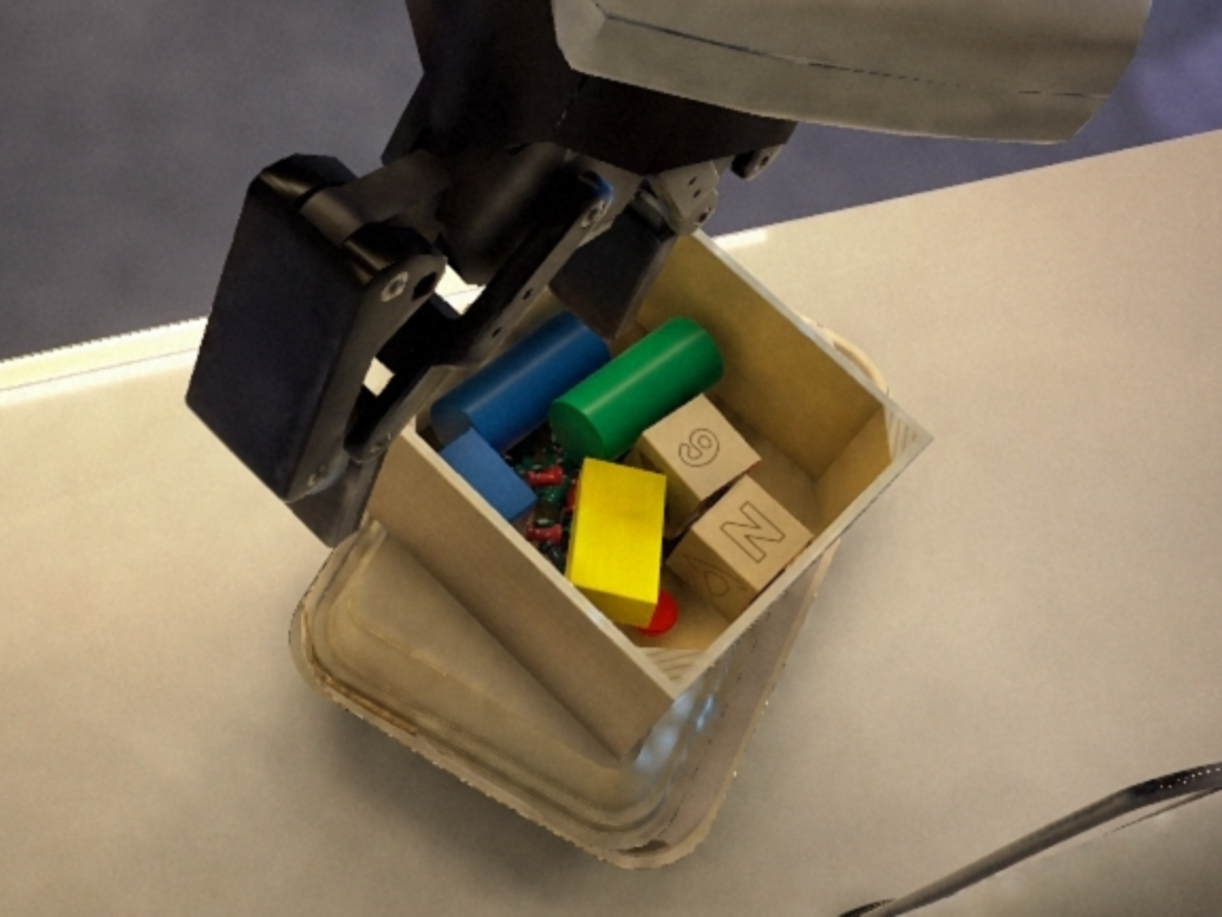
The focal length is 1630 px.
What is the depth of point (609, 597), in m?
0.493
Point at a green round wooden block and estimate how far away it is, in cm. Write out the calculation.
Location: (603, 400)
Endpoints: (560, 447), (711, 339)
Apparent size = √((711 - 560)² + (447 - 339)²) = 186 px
True size ≈ 6.2 cm
Distance = focal length × true size / apparent size = 1630 × 6.2 / 186 = 54.3 cm
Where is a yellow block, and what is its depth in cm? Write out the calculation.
Location: (612, 514)
Endpoints: (571, 537), (661, 548)
Apparent size = √((661 - 571)² + (548 - 537)²) = 91 px
True size ≈ 2.9 cm
Distance = focal length × true size / apparent size = 1630 × 2.9 / 91 = 51.9 cm
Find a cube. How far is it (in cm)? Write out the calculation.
Location: (749, 521)
Endpoints: (696, 591), (778, 505)
Apparent size = √((778 - 696)² + (591 - 505)²) = 119 px
True size ≈ 4.0 cm
Distance = focal length × true size / apparent size = 1630 × 4.0 / 119 = 54.8 cm
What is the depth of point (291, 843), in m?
0.563
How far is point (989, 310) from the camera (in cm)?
71.7
